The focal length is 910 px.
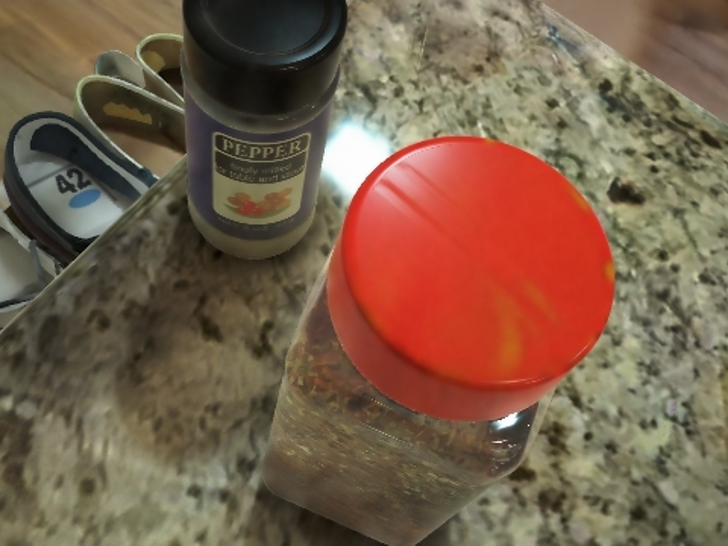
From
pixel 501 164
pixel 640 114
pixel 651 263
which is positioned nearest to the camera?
pixel 501 164

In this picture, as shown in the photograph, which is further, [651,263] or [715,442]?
[651,263]

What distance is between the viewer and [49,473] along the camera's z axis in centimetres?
28.9

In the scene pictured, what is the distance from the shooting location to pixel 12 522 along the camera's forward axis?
0.281 m

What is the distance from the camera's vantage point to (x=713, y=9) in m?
1.611

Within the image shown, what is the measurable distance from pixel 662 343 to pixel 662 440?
0.038m

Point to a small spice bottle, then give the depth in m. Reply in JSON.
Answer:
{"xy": [275, 202], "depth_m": 0.295}

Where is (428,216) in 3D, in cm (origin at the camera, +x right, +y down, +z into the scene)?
(1.3, -1.1, 17.9)

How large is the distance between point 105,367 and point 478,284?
0.174 meters

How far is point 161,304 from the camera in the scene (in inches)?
12.55

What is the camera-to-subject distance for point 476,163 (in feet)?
0.610

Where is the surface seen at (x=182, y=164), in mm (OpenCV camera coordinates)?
(-69, -41, 347)

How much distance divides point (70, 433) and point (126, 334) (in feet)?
0.124

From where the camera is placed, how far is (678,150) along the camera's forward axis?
1.255 ft

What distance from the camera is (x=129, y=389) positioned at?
0.304 meters

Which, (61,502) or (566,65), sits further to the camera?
(566,65)

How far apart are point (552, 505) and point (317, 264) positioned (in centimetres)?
11.8

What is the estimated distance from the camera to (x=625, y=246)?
0.358 m
